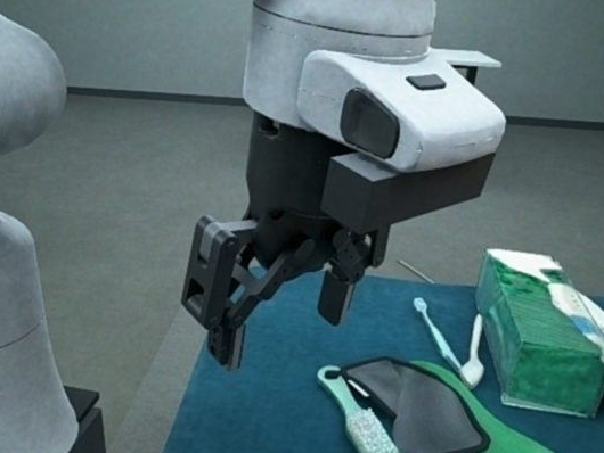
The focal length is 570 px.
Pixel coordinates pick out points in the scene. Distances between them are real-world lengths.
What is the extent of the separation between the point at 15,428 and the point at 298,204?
0.37 m

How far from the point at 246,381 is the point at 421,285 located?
375mm

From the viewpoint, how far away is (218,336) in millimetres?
335

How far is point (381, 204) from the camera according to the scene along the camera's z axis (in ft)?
0.80

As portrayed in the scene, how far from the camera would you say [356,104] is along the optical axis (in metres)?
0.25

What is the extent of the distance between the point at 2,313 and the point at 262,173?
286 millimetres

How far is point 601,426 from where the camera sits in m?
0.64

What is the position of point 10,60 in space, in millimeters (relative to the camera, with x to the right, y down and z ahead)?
(-222, -126, 432)

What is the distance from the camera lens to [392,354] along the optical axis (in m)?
0.74

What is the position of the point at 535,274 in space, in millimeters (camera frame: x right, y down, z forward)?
(312, 66, 786)

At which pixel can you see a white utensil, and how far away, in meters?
(468, 369), 0.703 meters

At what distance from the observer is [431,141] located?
232 millimetres

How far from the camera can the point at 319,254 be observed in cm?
35.0

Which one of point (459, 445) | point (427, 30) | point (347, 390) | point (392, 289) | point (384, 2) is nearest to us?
point (384, 2)

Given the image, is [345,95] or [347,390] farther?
[347,390]

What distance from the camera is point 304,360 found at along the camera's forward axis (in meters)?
0.71

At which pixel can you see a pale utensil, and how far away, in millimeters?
[439,340], 757 millimeters

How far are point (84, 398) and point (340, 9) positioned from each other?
51.7 cm

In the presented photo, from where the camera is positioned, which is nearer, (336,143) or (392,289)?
(336,143)
